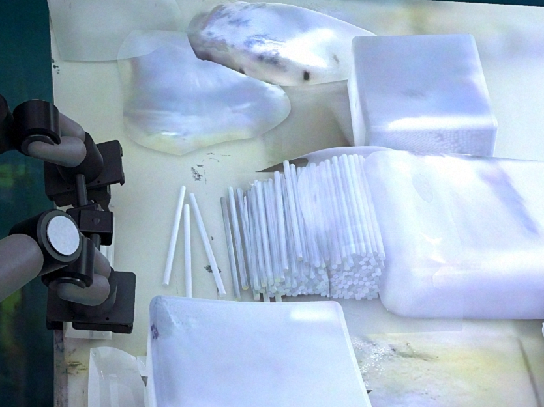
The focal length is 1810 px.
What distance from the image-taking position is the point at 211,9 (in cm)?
281.8

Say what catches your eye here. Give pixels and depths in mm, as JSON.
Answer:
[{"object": "clear plastic sheet", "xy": [128, 12], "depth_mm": 2788}, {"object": "glue stick", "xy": [234, 273], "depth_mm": 2339}]

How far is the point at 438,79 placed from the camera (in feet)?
8.423

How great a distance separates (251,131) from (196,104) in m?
0.092

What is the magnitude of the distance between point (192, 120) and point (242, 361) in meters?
0.655

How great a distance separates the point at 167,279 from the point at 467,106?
507mm

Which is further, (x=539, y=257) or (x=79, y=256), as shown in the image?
(x=539, y=257)

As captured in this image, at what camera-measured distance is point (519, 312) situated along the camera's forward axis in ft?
7.650

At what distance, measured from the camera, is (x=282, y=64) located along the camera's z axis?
8.892 feet

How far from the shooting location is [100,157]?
2.319 metres

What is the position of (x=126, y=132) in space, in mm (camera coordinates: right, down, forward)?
(-204, -100, 2557)

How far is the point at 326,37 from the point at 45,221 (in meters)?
0.890

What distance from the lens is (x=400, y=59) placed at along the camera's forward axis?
2612mm

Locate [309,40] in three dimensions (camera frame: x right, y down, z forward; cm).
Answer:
(5.6, -24.6, 273.4)

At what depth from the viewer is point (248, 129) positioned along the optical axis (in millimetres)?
2591

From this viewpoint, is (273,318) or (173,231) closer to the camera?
(273,318)

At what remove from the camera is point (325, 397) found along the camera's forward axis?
1.966 metres

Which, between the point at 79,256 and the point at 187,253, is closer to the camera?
the point at 79,256
